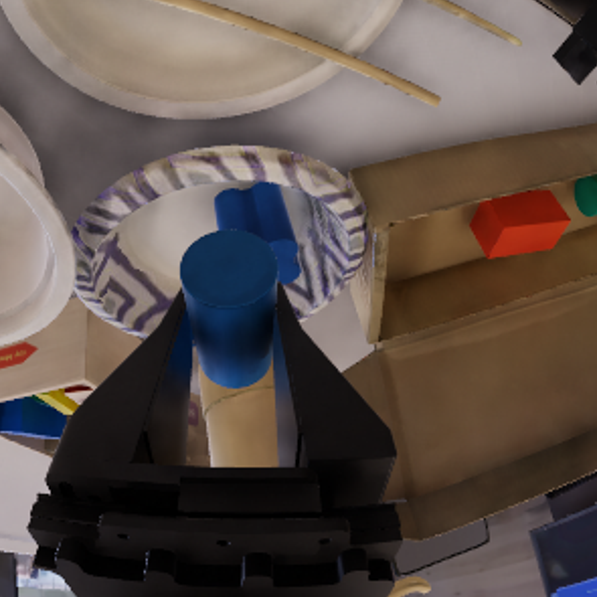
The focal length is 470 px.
Give me the width of the blue block at (223, 284), please.

Around 27 mm across.

